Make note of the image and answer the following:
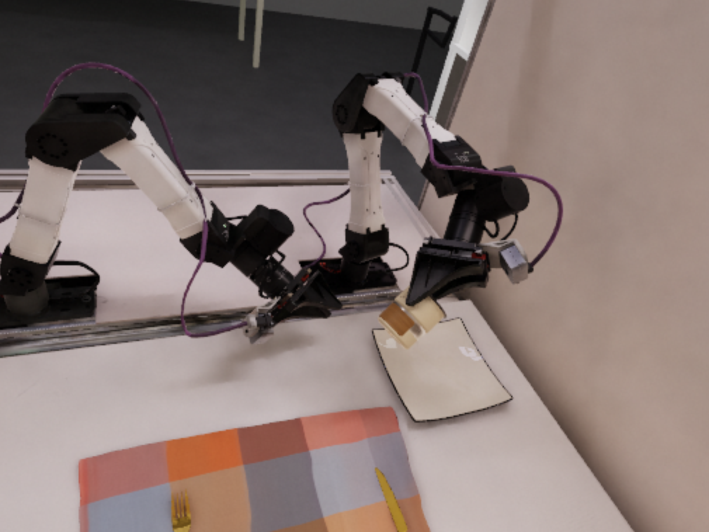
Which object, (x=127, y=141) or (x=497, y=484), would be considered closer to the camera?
(x=127, y=141)

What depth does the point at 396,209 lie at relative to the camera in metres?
1.390

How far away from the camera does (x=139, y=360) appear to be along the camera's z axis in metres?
0.874

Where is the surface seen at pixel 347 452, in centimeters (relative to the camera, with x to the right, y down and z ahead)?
(-1.1, 30.4, 81.4)

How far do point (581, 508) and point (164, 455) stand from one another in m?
0.675

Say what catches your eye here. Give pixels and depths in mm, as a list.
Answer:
- white square plate [440, 385]: 953 mm
- knife [399, 520]: 743 mm
- fork [177, 528]: 680 mm
- cream cup [414, 324]: 739 mm

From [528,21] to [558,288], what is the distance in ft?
1.734

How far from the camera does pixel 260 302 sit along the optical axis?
3.356ft

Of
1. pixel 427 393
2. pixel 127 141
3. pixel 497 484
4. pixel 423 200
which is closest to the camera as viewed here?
pixel 127 141

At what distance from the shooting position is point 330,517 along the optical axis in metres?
0.730

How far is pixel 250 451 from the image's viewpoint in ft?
2.572

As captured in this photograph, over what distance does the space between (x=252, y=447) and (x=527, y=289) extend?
62.3cm

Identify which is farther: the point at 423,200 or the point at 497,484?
the point at 423,200

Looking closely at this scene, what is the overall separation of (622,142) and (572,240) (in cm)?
19.3

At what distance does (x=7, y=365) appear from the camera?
2.685 ft

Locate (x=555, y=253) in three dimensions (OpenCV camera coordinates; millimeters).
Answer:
(388, -24, 960)

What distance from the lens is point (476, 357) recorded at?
1020mm

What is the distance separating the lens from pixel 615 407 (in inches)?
33.67
